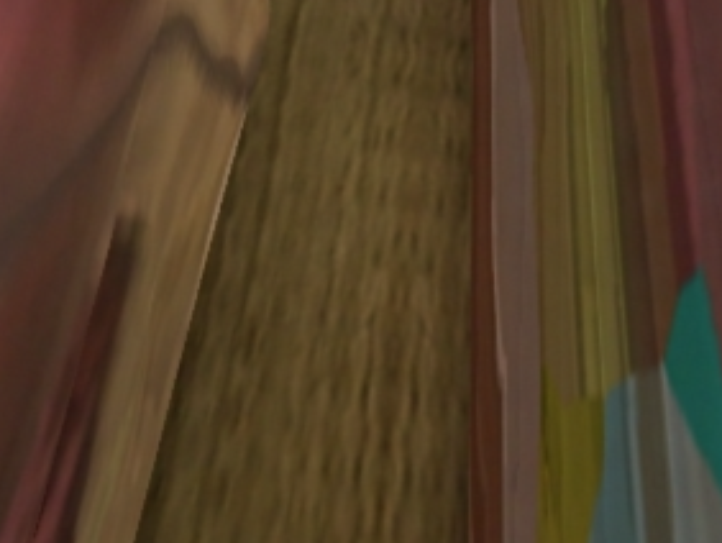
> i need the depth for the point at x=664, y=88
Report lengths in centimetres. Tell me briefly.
Measured from the camera, the point at x=664, y=88 is 10.2cm away.
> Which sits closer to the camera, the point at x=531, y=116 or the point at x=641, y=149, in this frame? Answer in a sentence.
Looking at the point at x=531, y=116 and the point at x=641, y=149, what sits nearer the lens is the point at x=641, y=149.
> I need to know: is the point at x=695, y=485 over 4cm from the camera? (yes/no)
yes
